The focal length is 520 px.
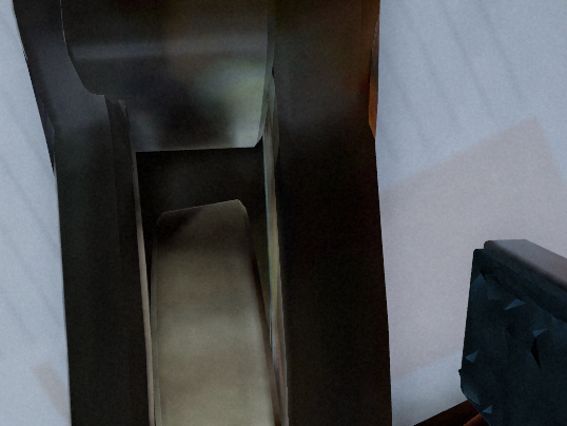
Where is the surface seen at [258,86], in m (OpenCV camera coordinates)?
(-0.004, -0.017, 0.068)

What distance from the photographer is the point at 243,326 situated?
0.060 meters

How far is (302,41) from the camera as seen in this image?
0.065 m

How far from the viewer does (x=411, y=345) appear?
0.408 ft

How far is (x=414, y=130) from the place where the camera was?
11.6cm

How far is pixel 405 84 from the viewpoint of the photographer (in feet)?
0.374

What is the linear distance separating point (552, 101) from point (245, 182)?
0.070m

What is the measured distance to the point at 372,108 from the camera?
0.077 m

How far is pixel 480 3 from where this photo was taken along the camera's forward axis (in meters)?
0.114

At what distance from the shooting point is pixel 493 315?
0.232 feet

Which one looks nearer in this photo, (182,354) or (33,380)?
(182,354)

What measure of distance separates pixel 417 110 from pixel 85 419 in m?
0.089

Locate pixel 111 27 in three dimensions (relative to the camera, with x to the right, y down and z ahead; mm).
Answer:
(-20, -21, 56)

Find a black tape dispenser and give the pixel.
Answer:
(188, 172)

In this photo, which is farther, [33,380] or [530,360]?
[33,380]

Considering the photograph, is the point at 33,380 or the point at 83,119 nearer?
the point at 83,119
